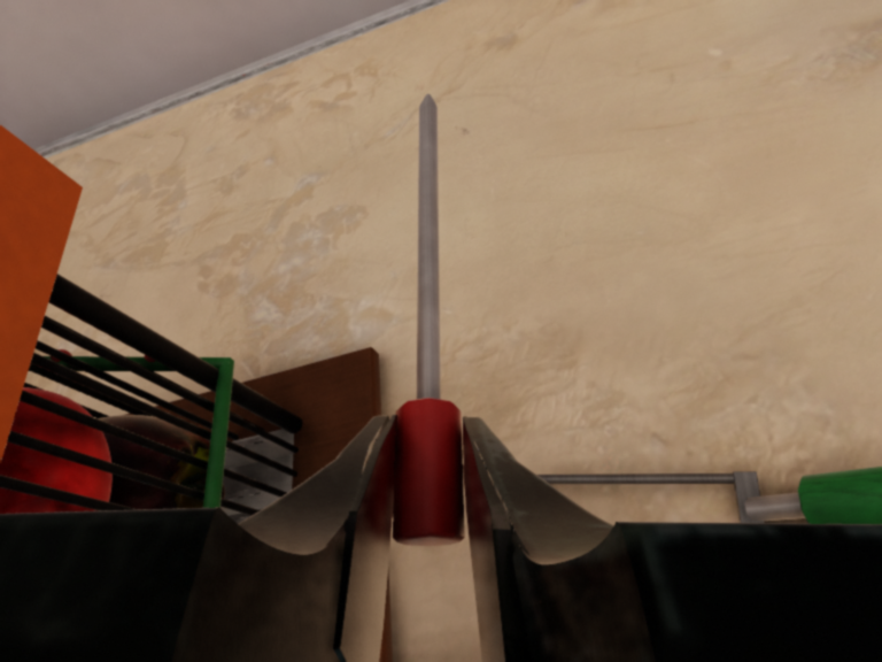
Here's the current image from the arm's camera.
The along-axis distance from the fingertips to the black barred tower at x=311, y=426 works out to eight centimetres.
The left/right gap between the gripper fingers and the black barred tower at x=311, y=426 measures six centimetres left.
